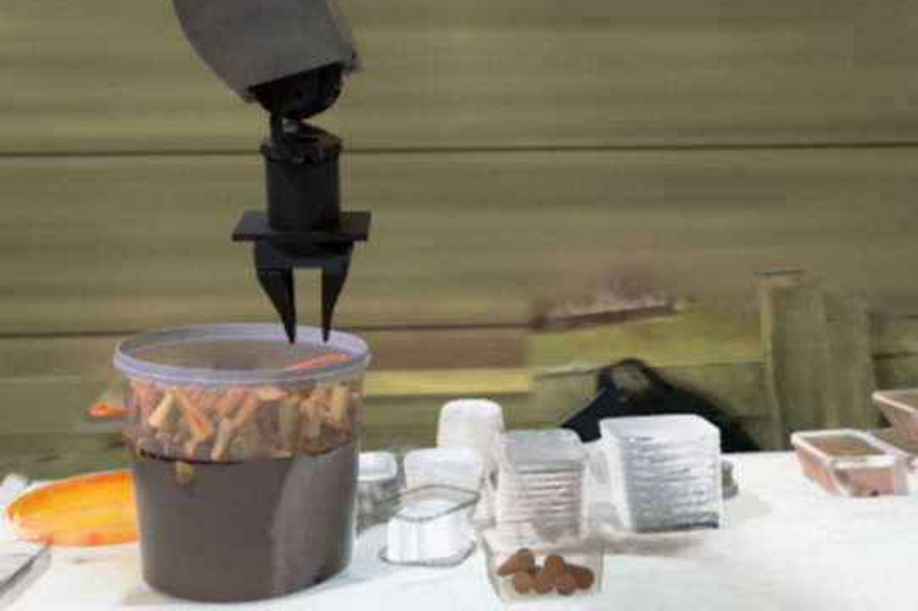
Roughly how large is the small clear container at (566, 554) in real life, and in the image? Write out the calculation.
Physical size ≈ 9.2 cm
Edge pixels: (486, 564), (604, 552)
Apparent size = √((604 - 486)² + (564 - 552)²) = 119 px
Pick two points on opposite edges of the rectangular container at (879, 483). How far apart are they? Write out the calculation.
Physical size ≈ 9.4 cm
Edge pixels: (801, 469), (894, 486)
Apparent size = √((894 - 801)² + (486 - 469)²) = 95 px
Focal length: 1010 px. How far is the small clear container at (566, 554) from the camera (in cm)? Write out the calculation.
Depth = focal length × physical size / apparent size = 1010 × 9.2 / 119 = 78.1 cm
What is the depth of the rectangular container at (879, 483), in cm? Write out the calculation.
Depth = focal length × physical size / apparent size = 1010 × 9.4 / 95 = 99.9 cm
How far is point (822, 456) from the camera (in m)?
0.994
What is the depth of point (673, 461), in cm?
90.1
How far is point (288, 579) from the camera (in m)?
0.770
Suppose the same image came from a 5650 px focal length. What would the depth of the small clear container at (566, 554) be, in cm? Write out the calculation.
Depth = focal length × physical size / apparent size = 5650 × 9.2 / 119 = 436.8 cm
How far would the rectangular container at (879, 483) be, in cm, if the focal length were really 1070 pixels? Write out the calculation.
Depth = focal length × physical size / apparent size = 1070 × 9.4 / 95 = 105.9 cm
